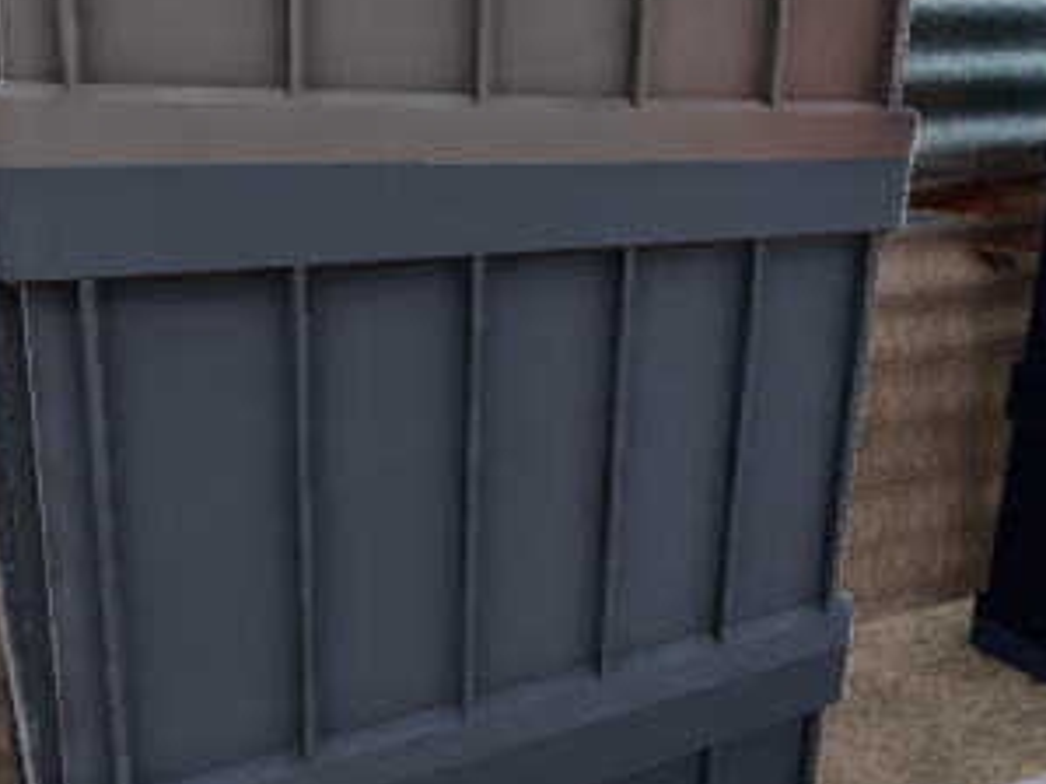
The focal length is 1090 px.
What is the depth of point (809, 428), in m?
0.591
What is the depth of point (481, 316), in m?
0.463
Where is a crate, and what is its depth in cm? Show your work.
Position in the image: (313, 449)
Edge pixels: (414, 776), (429, 164)
Apparent span = √((429 - 414)² + (776 - 164)²) = 612 px
True span ≈ 27.6 cm
Distance = focal length × true span / apparent span = 1090 × 27.6 / 612 = 49.2 cm
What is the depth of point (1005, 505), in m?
1.250
